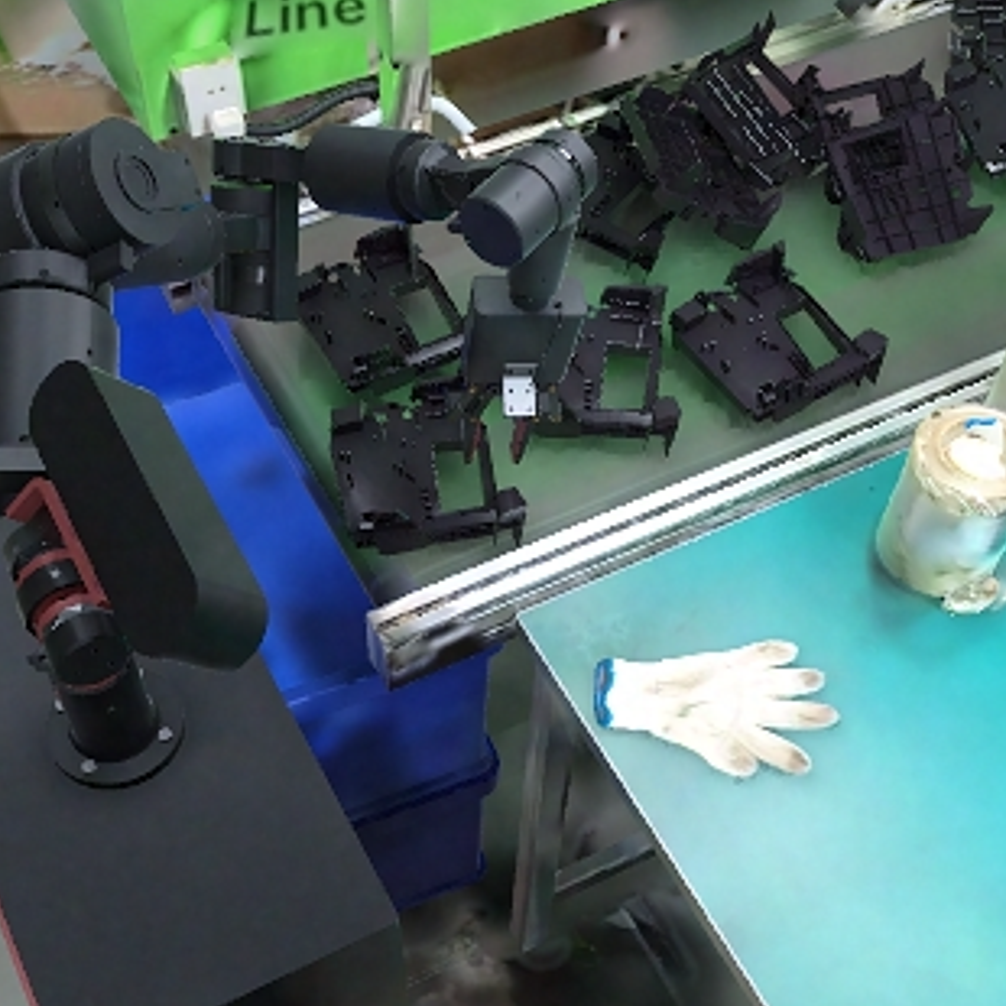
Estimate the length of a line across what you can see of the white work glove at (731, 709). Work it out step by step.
Physical span ≈ 22.1 cm
Edges: (597, 718), (830, 704)
Apparent span = √((830 − 597)² + (718 − 704)²) = 233 px
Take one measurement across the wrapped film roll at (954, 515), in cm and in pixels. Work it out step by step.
Physical span ≈ 18.8 cm
Edges: (921, 590), (1002, 409)
Apparent span = √((1002 − 921)² + (590 − 409)²) = 198 px
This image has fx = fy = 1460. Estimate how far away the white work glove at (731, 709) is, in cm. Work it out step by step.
Depth = focal length × physical span ÷ apparent span = 1460 × 22.1 ÷ 233 = 138.5 cm
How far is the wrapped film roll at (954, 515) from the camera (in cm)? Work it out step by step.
Depth = focal length × physical span ÷ apparent span = 1460 × 18.8 ÷ 198 = 138.6 cm
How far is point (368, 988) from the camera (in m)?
0.733
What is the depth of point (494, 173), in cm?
107.7
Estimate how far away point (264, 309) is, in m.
1.304
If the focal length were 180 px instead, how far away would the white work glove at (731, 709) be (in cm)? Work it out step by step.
Depth = focal length × physical span ÷ apparent span = 180 × 22.1 ÷ 233 = 17.1 cm
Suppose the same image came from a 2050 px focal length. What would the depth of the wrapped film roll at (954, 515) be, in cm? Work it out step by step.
Depth = focal length × physical span ÷ apparent span = 2050 × 18.8 ÷ 198 = 194.6 cm
